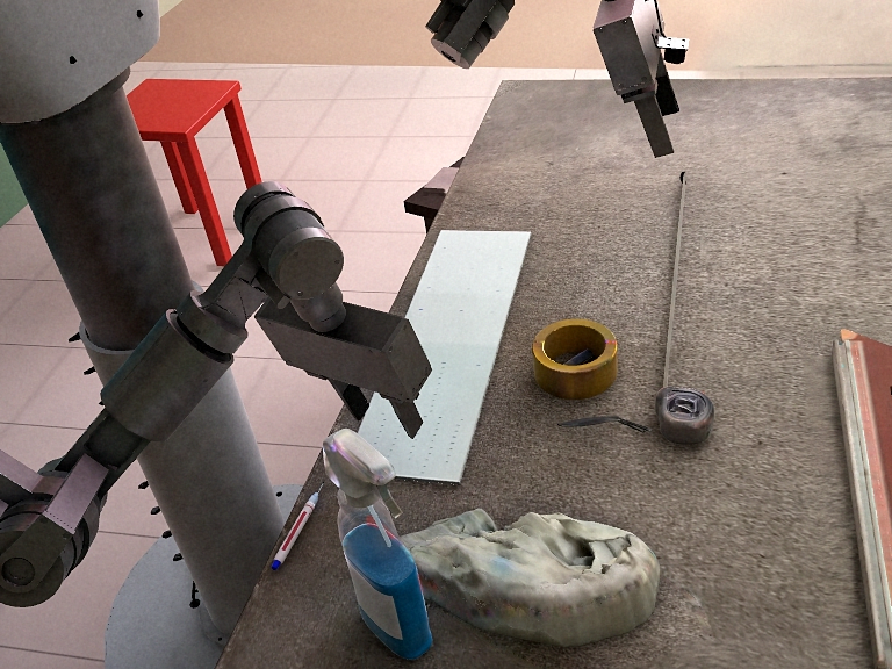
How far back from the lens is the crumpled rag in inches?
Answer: 37.3
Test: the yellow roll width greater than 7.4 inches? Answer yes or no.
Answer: No
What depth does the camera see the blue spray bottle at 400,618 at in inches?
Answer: 35.1
